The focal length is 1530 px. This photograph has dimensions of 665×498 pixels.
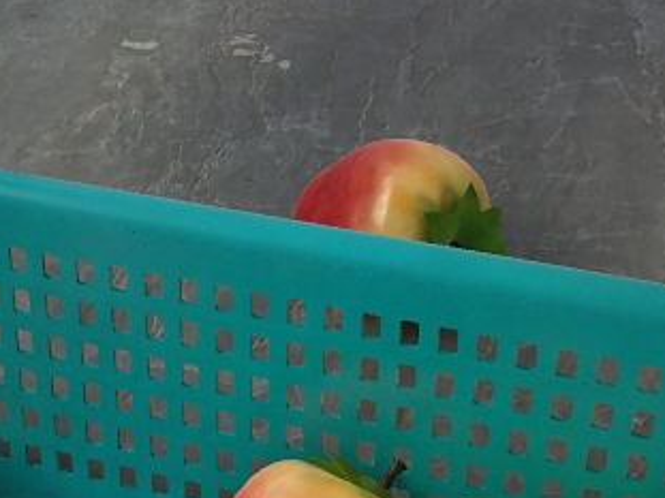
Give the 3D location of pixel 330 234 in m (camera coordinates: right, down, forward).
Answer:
(-0.001, -0.004, 0.408)

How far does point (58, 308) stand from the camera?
0.554 meters

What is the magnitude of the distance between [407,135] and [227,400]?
8.74 inches

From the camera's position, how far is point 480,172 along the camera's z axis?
1.994 feet

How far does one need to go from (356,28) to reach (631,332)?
13.35 inches

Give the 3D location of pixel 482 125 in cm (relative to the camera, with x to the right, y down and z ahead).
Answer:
(6.2, -5.1, 63.3)

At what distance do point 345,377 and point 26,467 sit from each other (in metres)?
0.116

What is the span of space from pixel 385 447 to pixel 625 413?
0.225 ft

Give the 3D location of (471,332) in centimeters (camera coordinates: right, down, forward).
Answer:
(3.6, 2.2, 40.0)

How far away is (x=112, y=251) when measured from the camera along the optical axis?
42.5 centimetres

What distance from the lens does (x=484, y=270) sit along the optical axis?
394 mm

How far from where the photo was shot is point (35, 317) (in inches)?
17.50

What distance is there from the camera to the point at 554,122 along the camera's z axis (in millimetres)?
632

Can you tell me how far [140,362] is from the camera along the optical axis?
1.441 ft

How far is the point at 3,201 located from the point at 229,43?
0.275 meters

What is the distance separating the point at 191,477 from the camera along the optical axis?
452 millimetres

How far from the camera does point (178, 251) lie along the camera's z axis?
41.8 cm
